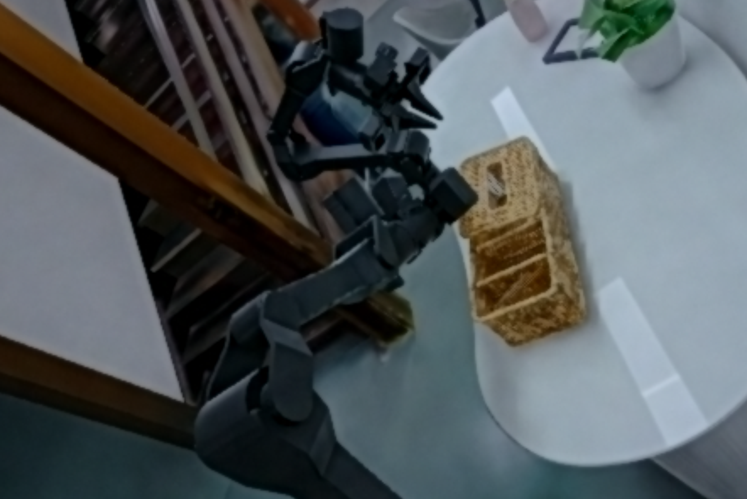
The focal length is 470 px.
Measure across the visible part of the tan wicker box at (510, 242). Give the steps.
True span ≈ 15.2 cm
Opposite edges: (470, 251), (567, 230)
Span in pixels = √((567 − 470)² + (251 − 230)²) = 99 px
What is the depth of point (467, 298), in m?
1.933
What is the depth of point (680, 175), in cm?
67.0
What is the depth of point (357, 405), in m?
2.012
